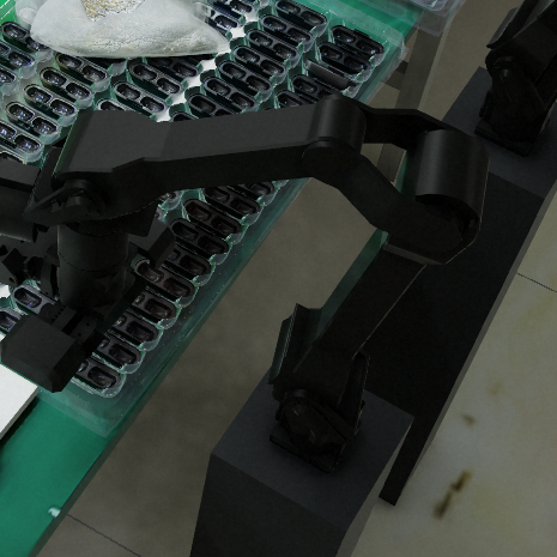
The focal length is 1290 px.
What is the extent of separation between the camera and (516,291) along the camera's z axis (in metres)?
2.29

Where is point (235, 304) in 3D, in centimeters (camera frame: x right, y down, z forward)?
(-7.4, 4.5, 219.1)

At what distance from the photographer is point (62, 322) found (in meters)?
1.05

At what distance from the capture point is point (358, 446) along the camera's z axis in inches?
47.12

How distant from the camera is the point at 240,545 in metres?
1.28

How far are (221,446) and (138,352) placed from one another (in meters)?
0.12

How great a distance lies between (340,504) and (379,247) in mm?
313

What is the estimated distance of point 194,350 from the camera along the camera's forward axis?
2127 mm

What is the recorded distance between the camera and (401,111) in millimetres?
895

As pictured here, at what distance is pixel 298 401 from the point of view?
42.39 inches

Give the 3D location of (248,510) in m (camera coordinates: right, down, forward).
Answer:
(-0.028, 0.219, 1.214)

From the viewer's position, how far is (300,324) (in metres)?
1.08

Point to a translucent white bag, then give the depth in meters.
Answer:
[161, 0], 1.414 meters
